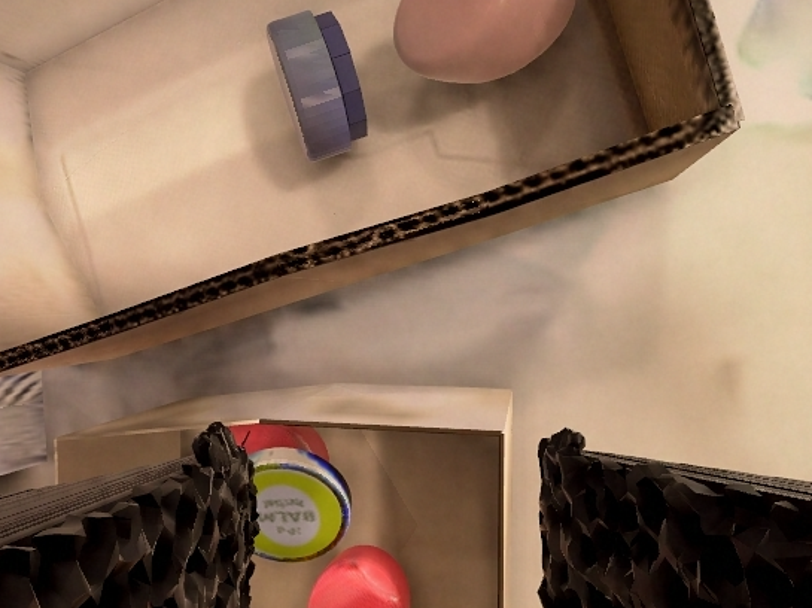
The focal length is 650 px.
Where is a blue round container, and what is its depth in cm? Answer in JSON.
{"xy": [309, 97], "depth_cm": 16.1}
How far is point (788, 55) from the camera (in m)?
0.17
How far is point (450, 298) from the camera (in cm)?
19.2
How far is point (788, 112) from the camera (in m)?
0.17
